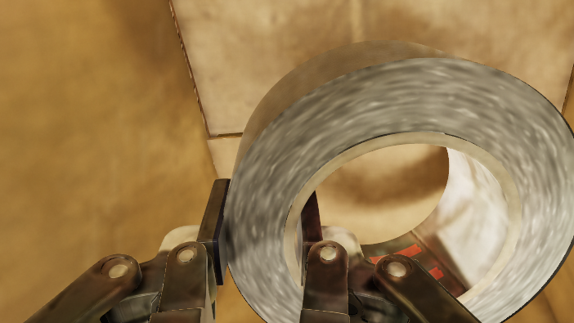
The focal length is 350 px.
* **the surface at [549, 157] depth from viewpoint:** 0.114 m.
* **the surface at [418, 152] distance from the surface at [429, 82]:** 0.114 m.
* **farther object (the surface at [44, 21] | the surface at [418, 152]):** The surface at [418, 152].
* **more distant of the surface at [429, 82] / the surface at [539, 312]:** The surface at [539, 312].
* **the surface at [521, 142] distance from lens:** 0.112 m.
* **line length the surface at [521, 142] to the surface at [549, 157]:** 0.012 m.
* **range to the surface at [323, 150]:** 0.112 m.
